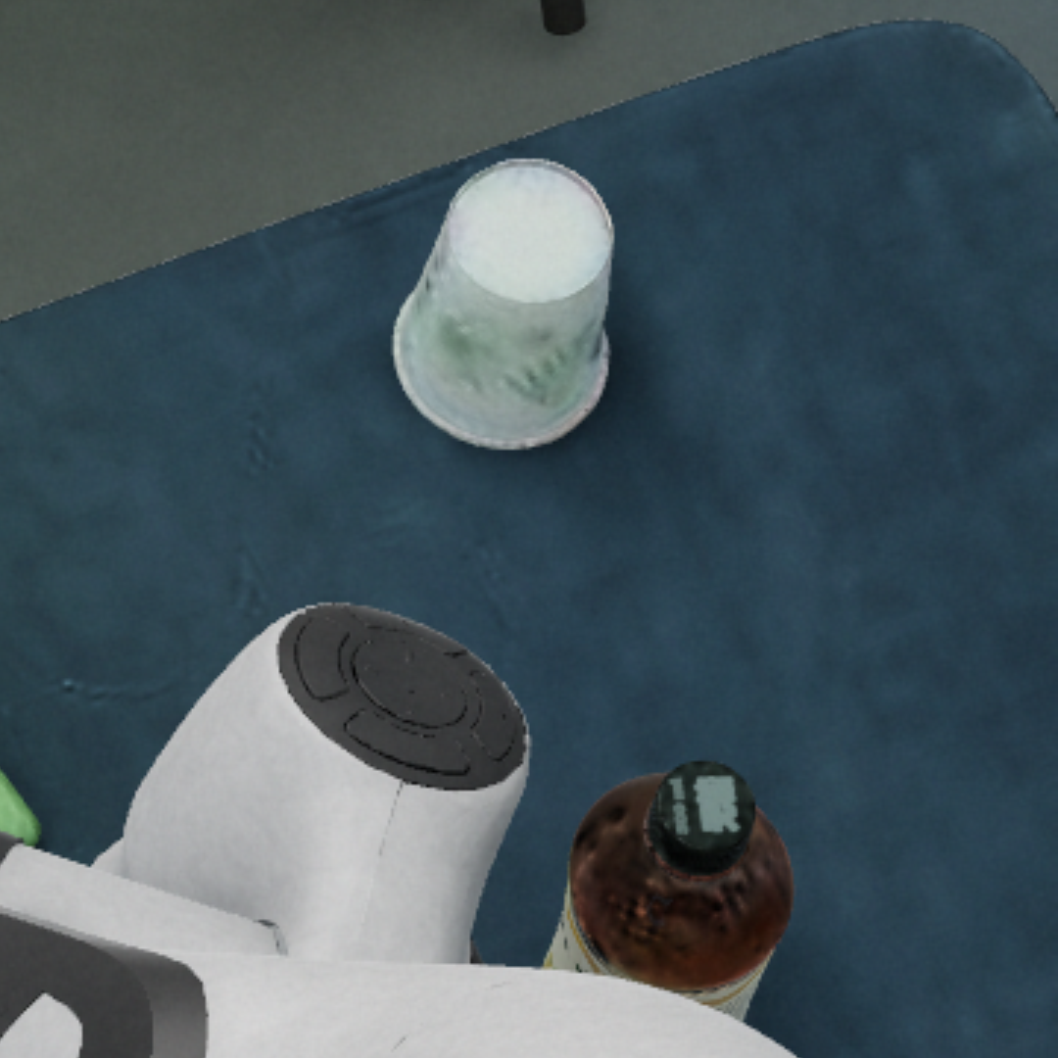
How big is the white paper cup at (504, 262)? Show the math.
Actual size ≈ 10.3 cm
Opposite edges: (496, 449), (509, 159)
Apparent size = sqrt((509 - 496)^2 + (449 - 159)^2) = 290 px
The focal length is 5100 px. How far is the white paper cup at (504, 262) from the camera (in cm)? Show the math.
Depth = focal length * actual size / apparent size = 5100 * 10.3 / 290 = 181.1 cm
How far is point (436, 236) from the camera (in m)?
1.769
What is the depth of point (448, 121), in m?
2.663
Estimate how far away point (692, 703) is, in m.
1.698
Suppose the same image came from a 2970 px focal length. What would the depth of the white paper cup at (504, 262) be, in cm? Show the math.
Depth = focal length * actual size / apparent size = 2970 * 10.3 / 290 = 105.5 cm
